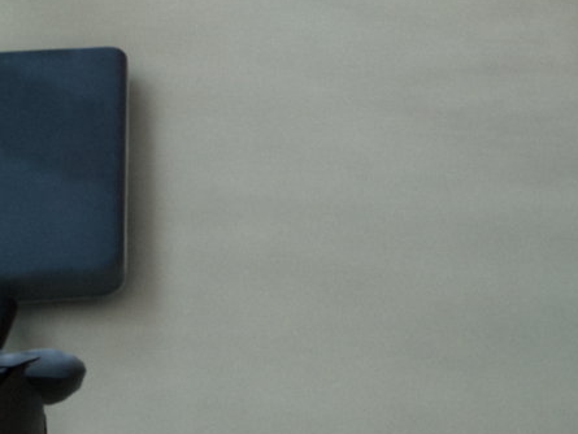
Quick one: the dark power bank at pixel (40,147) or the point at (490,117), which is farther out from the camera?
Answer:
The point at (490,117).
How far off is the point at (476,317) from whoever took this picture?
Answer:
Approx. 21.1 centimetres.
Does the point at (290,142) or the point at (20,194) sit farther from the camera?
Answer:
The point at (290,142).
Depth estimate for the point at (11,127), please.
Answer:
Approx. 23.7 centimetres.
